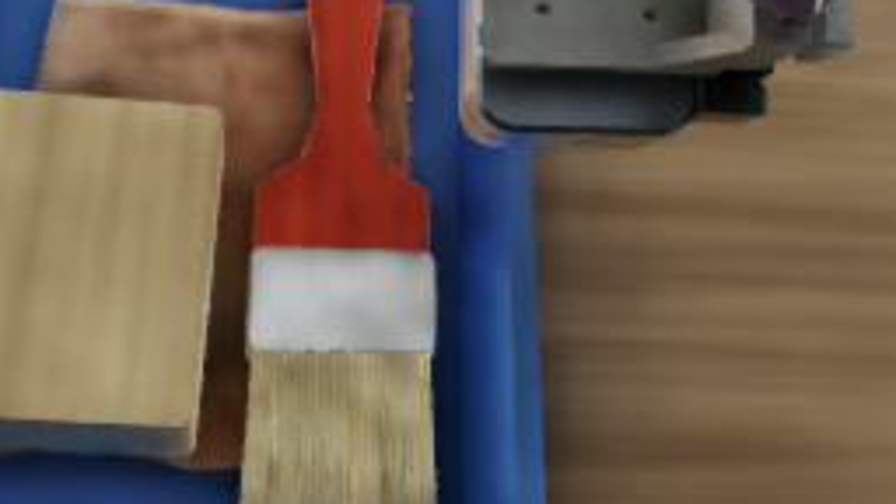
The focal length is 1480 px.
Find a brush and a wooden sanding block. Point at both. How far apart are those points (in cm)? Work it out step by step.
Brush: pixel (351, 285), depth: about 39.5 cm
Wooden sanding block: pixel (96, 260), depth: about 37.0 cm
Offset across the image: about 6.2 cm
Depth offset = 39.5 - 37.0 = 2.5 cm
Straight-line distance = sqrt(offset across the image^2 + depth offset^2) = sqrt(6.2^2 + 2.5^2) = 6.7 cm
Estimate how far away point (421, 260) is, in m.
0.40
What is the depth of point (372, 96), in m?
0.44
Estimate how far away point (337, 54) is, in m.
0.43
